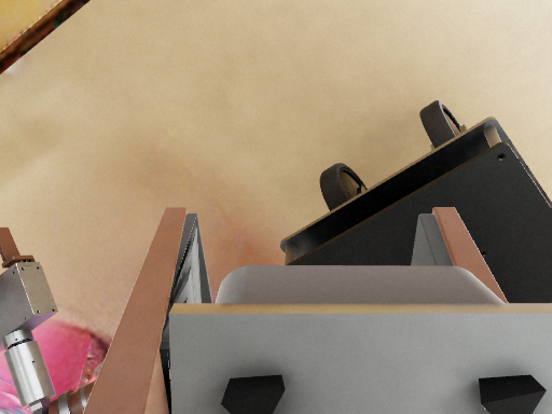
Between point x=451, y=159 and point x=74, y=372, the one more in the foreground is point x=451, y=159.
Between point x=184, y=228 and point x=359, y=181, the one more in the foreground is point x=184, y=228.
Between point x=423, y=259 and point x=7, y=242, the one more in the foreground is point x=423, y=259.
Point x=451, y=159 lies at a distance from point x=151, y=259 of about 1.07 m.
Looking through the camera, point x=151, y=259 is about 0.11 m away.
